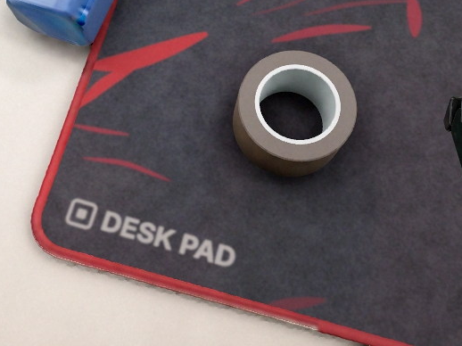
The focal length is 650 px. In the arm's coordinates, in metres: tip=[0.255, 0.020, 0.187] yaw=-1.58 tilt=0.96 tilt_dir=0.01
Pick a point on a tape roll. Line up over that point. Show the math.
Tape roll: at (283, 66)
Going straight down, the gripper lands at: (179, 264)
Offset right in the picture ≈ 0.045 m
Offset up in the picture ≈ 0.077 m
Picture right, in the arm's axes = (cos(yaw), sin(yaw)) = (cos(-1.58), sin(-1.58)) = (-0.009, -1.000)
Picture up, in the arm's axes = (-sin(yaw), cos(yaw)) = (1.000, -0.009)
Move = offset right × picture right + offset up × picture up = 0.045 × (-0.009, -1.000) + 0.077 × (1.000, -0.009) = (0.077, -0.046) m
New position = tip + move = (0.255, 0.020) + (0.077, -0.046) = (0.332, -0.026) m
Length of the move = √(0.077² + (-0.046)²) = 0.090 m
Lined up to begin with (within 0.02 m)? 0.090 ≥ 0.02, so no
